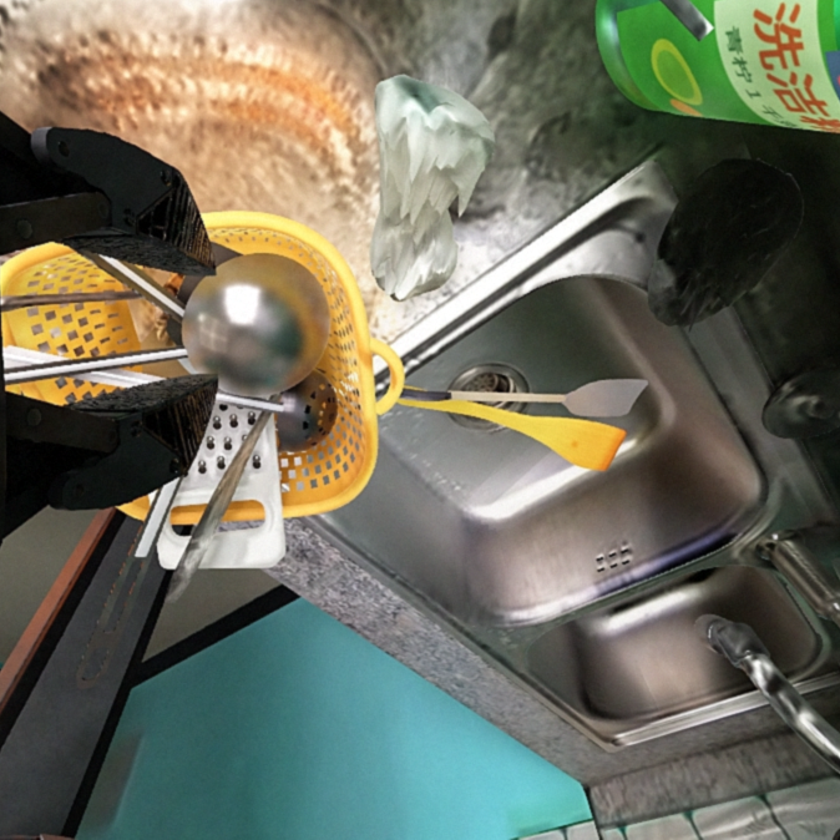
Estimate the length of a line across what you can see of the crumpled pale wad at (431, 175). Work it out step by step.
True span ≈ 13.0 cm
Edges: (428, 291), (435, 84)
Apparent span = √((435 − 428)² + (291 − 84)²) = 207 px
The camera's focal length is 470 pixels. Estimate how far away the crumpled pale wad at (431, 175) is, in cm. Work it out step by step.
Distance = focal length × true span / apparent span = 470 × 13.0 / 207 = 29.5 cm
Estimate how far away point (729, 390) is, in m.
0.40
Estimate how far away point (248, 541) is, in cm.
36.4
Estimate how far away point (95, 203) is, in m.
0.11
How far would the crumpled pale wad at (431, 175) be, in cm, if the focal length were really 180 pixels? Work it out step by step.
Distance = focal length × true span / apparent span = 180 × 13.0 / 207 = 11.3 cm
